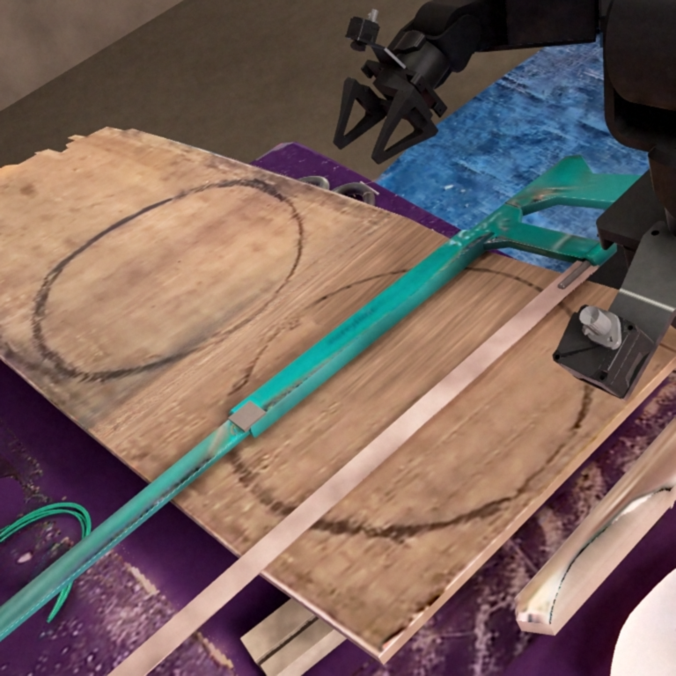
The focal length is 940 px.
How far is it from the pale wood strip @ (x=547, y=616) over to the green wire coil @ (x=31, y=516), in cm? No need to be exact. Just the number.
35
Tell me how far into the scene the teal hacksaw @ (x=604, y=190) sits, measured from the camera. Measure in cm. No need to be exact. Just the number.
56
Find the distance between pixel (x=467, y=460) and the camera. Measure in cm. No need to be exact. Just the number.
44
